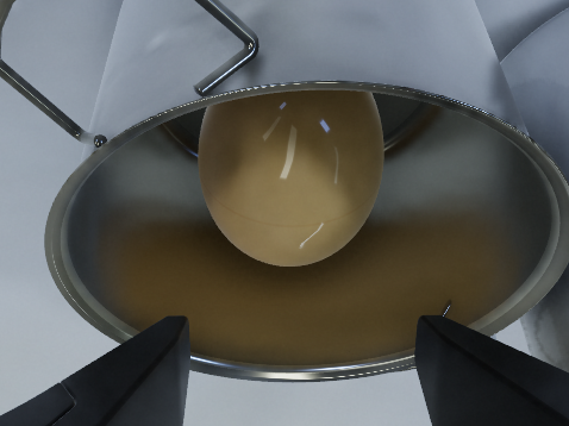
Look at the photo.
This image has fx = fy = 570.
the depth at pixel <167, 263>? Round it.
about 15 centimetres

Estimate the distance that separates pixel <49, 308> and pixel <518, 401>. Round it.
about 22 centimetres

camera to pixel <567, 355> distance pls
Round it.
about 11 centimetres

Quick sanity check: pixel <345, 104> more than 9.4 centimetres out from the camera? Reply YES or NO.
YES

